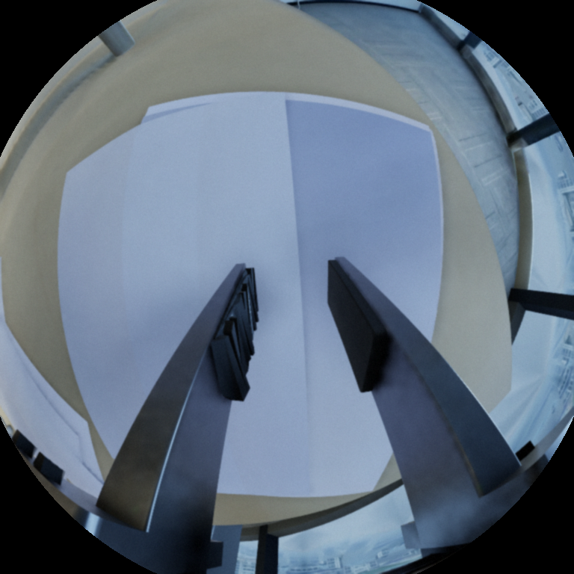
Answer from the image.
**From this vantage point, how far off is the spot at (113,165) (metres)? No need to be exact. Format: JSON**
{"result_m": 0.10}

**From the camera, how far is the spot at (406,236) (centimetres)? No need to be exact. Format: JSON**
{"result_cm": 11}

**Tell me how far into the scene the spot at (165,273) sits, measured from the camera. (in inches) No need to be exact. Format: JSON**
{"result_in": 4}

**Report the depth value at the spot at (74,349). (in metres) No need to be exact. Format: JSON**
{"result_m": 0.12}

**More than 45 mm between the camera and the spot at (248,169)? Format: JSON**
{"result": true}

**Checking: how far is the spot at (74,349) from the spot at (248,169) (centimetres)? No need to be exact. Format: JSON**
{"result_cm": 20}

